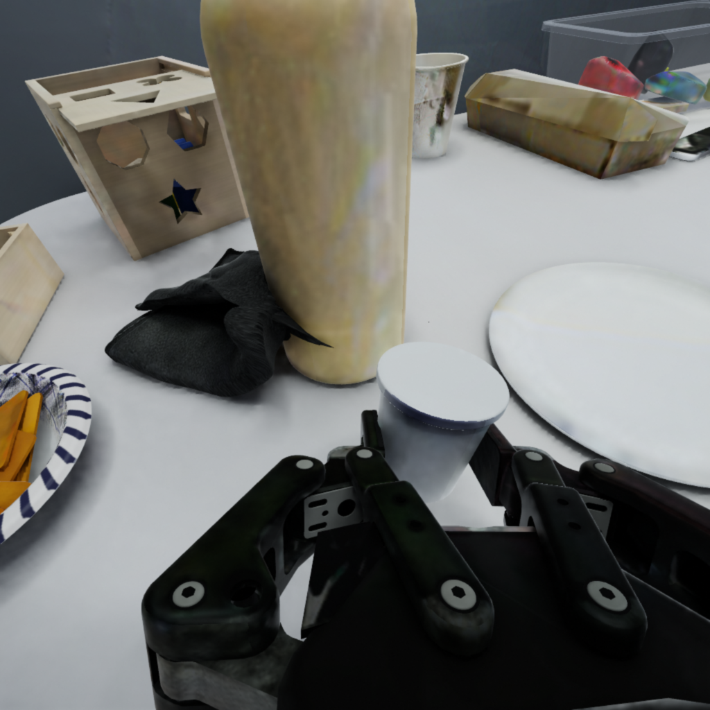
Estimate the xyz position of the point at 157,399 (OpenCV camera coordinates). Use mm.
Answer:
(-139, 31, 270)

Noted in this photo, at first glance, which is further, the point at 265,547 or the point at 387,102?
the point at 387,102

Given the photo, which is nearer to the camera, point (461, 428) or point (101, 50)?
point (461, 428)

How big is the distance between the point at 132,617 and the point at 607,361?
0.313 metres

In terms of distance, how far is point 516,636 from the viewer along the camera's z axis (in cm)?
6.5

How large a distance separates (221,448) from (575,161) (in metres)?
0.525

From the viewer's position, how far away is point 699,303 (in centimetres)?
29.3

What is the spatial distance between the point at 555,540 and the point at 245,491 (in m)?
0.178

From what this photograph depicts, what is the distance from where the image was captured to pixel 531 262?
13.95 inches

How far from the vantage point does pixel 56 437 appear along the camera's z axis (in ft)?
0.790

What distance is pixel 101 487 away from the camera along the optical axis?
22.6 cm

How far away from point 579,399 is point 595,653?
0.687 ft

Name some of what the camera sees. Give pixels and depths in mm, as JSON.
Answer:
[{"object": "small white cup", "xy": [425, 419], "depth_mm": 120}, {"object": "wooden shape sorter cube", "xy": [93, 116], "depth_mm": 283}, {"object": "black cloth", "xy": [221, 344], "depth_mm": 262}, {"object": "brown cardboard box", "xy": [577, 115], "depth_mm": 463}]

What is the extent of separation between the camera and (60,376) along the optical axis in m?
0.243

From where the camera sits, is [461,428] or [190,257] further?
[190,257]

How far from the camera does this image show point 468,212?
428 millimetres

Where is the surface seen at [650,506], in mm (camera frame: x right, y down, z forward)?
(76, 39, 99)

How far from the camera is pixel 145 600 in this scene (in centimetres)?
6.8
